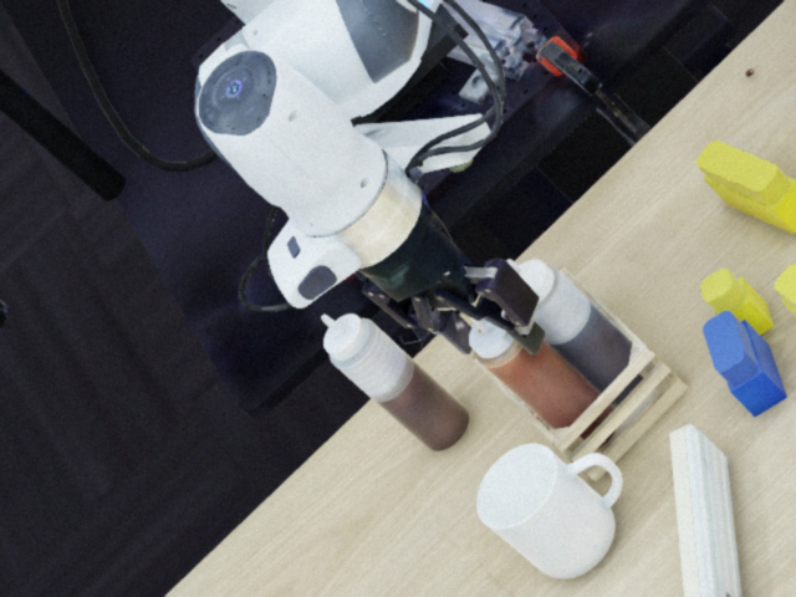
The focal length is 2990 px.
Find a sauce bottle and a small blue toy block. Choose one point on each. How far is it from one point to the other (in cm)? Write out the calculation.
Sauce bottle: pixel (433, 422), depth: about 254.9 cm
Small blue toy block: pixel (743, 356), depth: about 232.8 cm
Offset in the image plane: about 24.6 cm
Depth offset = 254.9 - 232.8 = 22.1 cm
Distance = sqrt(offset in the image plane^2 + depth offset^2) = sqrt(24.6^2 + 22.1^2) = 33.1 cm
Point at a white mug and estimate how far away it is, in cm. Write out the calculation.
Pixel: (550, 527)
Edge pixels: (476, 499), (614, 521)
Span in pixels = sqrt((614 - 476)^2 + (521 - 499)^2) = 140 px
Physical span: about 11.2 cm
Depth = focal length * physical span / span in pixels = 2990 * 11.2 / 140 = 239.2 cm
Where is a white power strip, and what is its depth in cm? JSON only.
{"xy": [689, 457], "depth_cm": 231.5}
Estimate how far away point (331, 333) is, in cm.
250.7
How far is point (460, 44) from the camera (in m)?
2.23
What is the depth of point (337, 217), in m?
2.23
